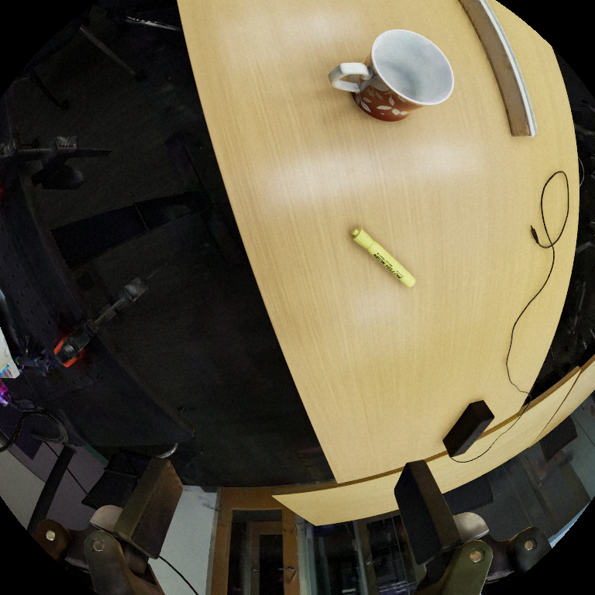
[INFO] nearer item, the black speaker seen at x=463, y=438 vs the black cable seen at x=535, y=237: the black cable
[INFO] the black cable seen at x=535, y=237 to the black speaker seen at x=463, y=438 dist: 545 mm
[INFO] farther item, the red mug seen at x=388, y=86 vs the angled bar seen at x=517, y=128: the angled bar
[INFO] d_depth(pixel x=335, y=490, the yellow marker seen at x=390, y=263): 386 mm
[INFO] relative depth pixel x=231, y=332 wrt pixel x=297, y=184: 967 mm
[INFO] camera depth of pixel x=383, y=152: 262 mm
